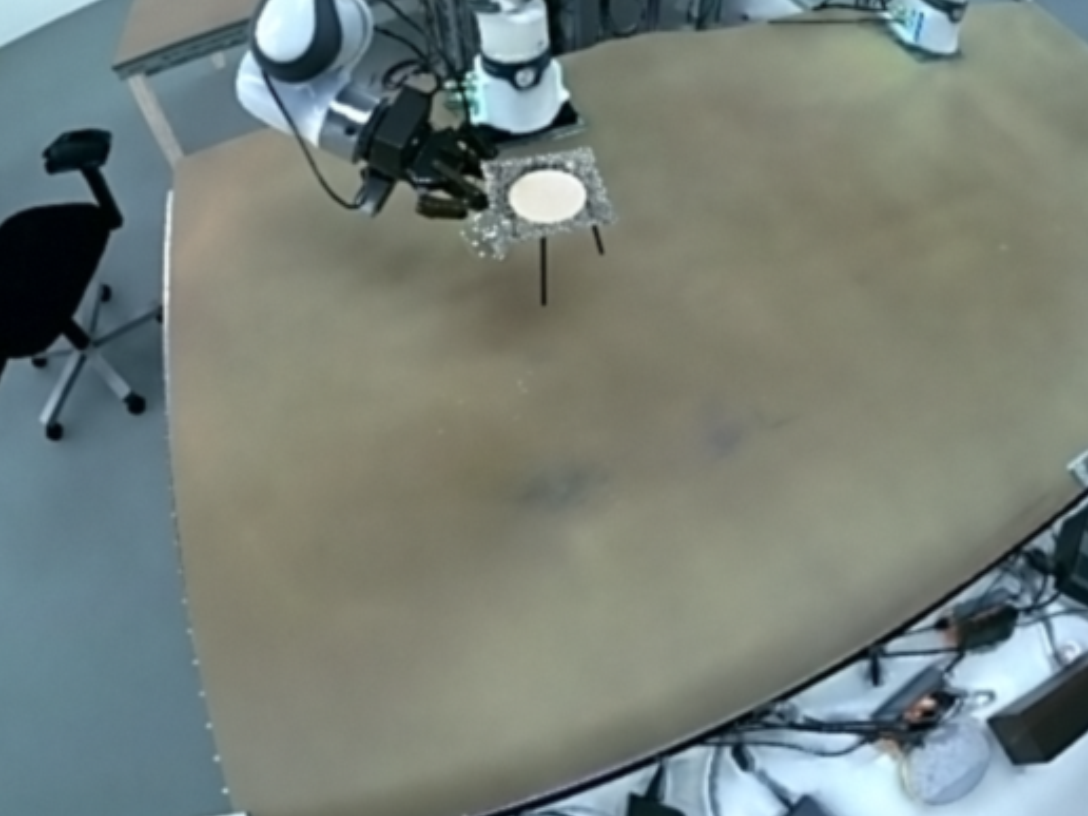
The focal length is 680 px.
| distant one of the wire gauze, the office chair | the office chair |
| width of the wire gauze | 0.125 metres |
